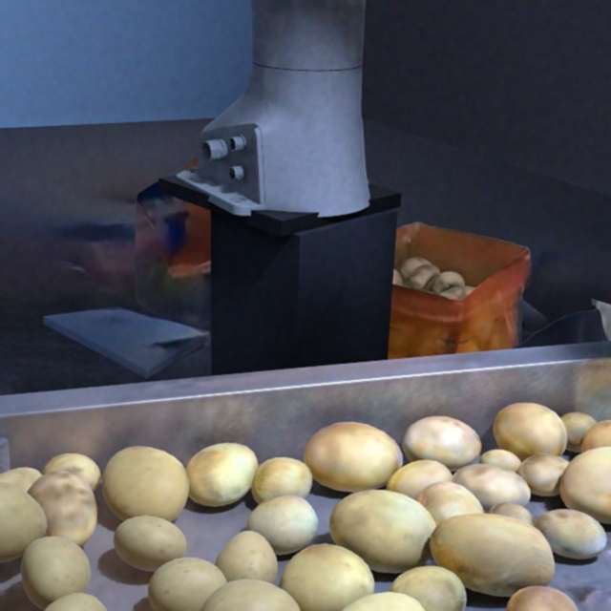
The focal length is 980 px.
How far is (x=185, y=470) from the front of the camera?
50.6 centimetres

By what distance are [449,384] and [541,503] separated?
0.08 metres

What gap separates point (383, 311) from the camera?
106.2cm

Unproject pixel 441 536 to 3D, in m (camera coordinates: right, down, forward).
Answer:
(0.060, 0.102, 0.432)

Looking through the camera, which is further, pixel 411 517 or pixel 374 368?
pixel 374 368

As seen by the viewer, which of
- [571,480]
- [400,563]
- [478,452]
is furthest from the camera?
[478,452]

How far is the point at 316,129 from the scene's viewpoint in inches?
37.18

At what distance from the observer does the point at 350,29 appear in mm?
928

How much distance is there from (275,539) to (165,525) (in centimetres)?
5.3

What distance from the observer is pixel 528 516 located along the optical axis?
0.48 metres

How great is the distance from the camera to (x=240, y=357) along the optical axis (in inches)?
41.67

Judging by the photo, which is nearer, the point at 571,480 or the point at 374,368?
the point at 571,480

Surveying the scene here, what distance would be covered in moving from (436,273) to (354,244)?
0.41 m

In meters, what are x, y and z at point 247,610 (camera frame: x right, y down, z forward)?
(-0.023, 0.120, 0.383)

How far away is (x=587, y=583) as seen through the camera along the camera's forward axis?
454mm

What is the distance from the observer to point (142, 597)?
0.43m

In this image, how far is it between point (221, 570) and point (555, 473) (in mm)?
189

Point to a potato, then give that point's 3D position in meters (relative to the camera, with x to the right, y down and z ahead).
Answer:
(567, 534), at (0.124, 0.108, 0.461)
